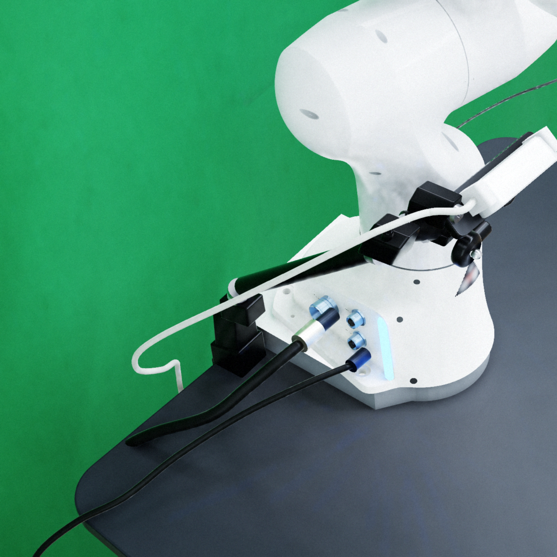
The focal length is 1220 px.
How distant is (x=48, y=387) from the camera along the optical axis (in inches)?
61.56

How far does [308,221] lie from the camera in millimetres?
1951

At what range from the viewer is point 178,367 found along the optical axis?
3.936 ft

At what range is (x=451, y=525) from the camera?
1.06 meters

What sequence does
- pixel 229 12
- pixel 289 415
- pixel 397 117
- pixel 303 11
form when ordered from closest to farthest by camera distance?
1. pixel 397 117
2. pixel 289 415
3. pixel 229 12
4. pixel 303 11

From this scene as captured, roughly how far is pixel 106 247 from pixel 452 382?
23.01 inches

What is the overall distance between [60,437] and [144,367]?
176 millimetres

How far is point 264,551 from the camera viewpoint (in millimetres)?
1064

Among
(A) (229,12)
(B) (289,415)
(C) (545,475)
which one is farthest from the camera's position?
(A) (229,12)

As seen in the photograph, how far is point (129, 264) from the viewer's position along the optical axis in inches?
63.98

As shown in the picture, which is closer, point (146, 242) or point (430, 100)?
point (430, 100)

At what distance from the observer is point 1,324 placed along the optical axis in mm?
1453

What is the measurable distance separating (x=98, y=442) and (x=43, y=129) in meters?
0.51

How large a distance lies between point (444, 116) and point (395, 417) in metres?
0.33

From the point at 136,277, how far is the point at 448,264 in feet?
2.24

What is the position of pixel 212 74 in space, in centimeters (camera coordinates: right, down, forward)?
(-8.7, -26.8, 160.0)

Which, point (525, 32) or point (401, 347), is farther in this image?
point (401, 347)

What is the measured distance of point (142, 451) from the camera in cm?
115.8

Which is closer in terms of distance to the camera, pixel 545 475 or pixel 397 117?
pixel 397 117

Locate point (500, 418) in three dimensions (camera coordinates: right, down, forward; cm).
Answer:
(20.9, 13.2, 114.1)

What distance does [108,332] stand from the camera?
5.359 ft

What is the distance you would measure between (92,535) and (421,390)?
79.5cm

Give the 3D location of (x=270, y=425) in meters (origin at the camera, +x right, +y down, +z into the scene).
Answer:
(-0.008, 0.141, 1.165)
